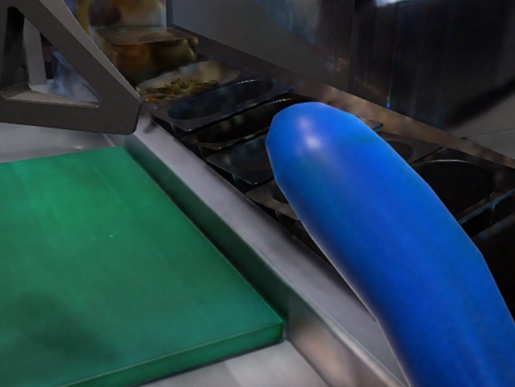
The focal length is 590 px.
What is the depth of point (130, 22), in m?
1.062
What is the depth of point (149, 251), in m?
0.553
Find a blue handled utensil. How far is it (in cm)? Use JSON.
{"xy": [340, 168], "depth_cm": 11.6}
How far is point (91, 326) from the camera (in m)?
0.448
